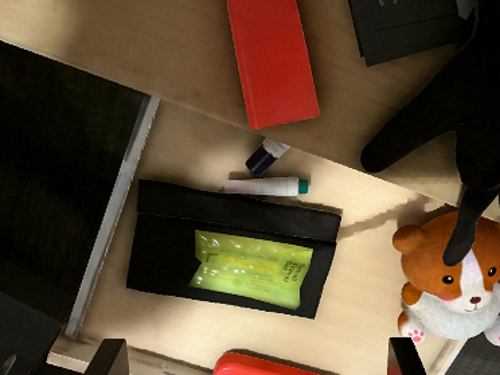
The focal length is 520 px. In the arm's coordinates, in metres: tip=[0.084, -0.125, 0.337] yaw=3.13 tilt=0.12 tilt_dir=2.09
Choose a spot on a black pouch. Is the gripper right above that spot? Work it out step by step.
Black pouch: pixel (170, 264)
Spot straight below the gripper: (253, 139)
Error right in the image ≈ -0.074 m
Error up in the image ≈ -0.105 m
Image right, in the arm's axes = (cos(yaw), sin(yaw)) = (cos(3.13), sin(3.13)) = (-1.000, 0.012)
Image up, in the arm's axes = (-sin(yaw), cos(yaw)) = (-0.012, -1.000)
Move = error right * image right + error up * image up = -0.074 * (-1.000, 0.012) + (-0.105) * (-0.012, -1.000) = (0.075, 0.104) m
New position = tip + move = (0.084, -0.125) + (0.075, 0.104) = (0.159, -0.021) m
Distance to move = sqrt(0.075^2 + 0.104^2) = 0.128 m
Lined up (within 0.02 m)? 0.128 >= 0.02, so no
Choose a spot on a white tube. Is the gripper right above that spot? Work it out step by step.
White tube: pixel (272, 184)
Spot straight below the gripper: (253, 139)
Error right in the image ≈ 0.013 m
Error up in the image ≈ -0.033 m
Image right, in the arm's axes = (cos(yaw), sin(yaw)) = (cos(3.13), sin(3.13)) = (-1.000, 0.012)
Image up, in the arm's axes = (-sin(yaw), cos(yaw)) = (-0.012, -1.000)
Move = error right * image right + error up * image up = 0.013 * (-1.000, 0.012) + (-0.033) * (-0.012, -1.000) = (-0.013, 0.033) m
New position = tip + move = (0.084, -0.125) + (-0.013, 0.033) = (0.071, -0.092) m
Distance to move = sqrt((-0.013)^2 + 0.033^2) = 0.035 m
Lined up (within 0.02 m)? 0.035 >= 0.02, so no
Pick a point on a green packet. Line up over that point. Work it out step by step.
Green packet: pixel (222, 272)
Spot straight below the gripper: (253, 139)
Error right in the image ≈ -0.030 m
Error up in the image ≈ -0.112 m
Image right, in the arm's axes = (cos(yaw), sin(yaw)) = (cos(3.13), sin(3.13)) = (-1.000, 0.012)
Image up, in the arm's axes = (-sin(yaw), cos(yaw)) = (-0.012, -1.000)
Move = error right * image right + error up * image up = -0.030 * (-1.000, 0.012) + (-0.112) * (-0.012, -1.000) = (0.031, 0.112) m
New position = tip + move = (0.084, -0.125) + (0.031, 0.112) = (0.115, -0.013) m
Distance to move = sqrt(0.031^2 + 0.112^2) = 0.116 m
Lined up before moving (within 0.02 m)? 0.116 >= 0.02, so no
